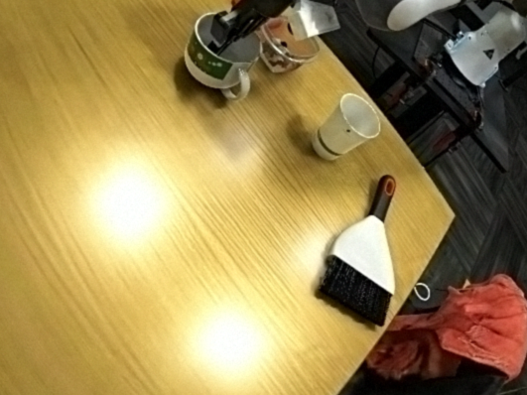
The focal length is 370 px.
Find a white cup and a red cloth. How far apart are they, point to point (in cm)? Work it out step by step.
White cup: pixel (352, 111), depth ≈ 64.8 cm
Red cloth: pixel (489, 323), depth ≈ 63.2 cm
Offset across the image ≈ 54.9 cm
Depth offset = 64.8 − 63.2 = 1.6 cm
Total distance = √(offset across the image² + depth offset²) = √(54.9² + 1.6²) = 54.9 cm
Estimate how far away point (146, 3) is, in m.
0.664
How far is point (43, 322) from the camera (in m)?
0.370
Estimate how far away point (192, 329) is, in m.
0.442
